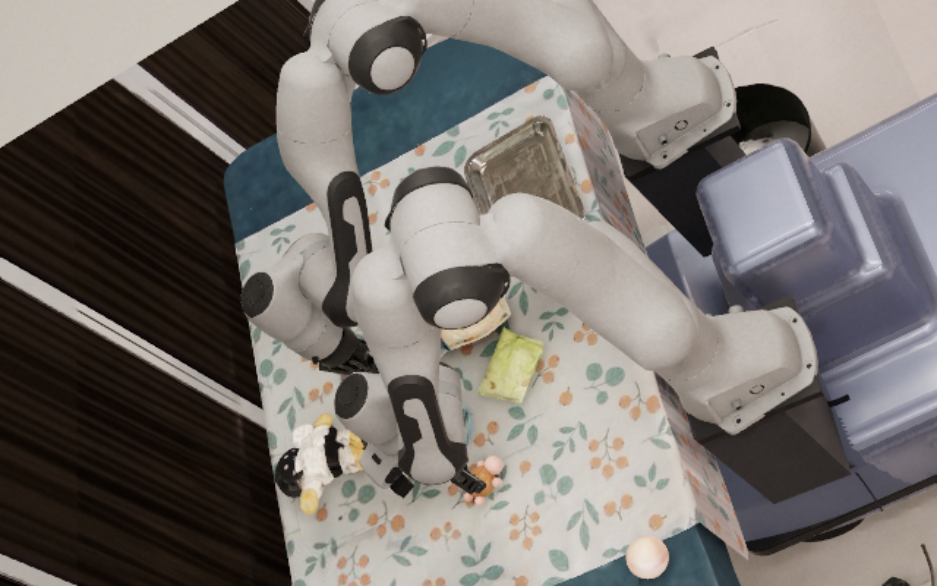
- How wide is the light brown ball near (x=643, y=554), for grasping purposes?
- ~0.06 metres
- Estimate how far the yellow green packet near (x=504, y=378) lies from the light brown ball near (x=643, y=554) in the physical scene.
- ~0.44 metres
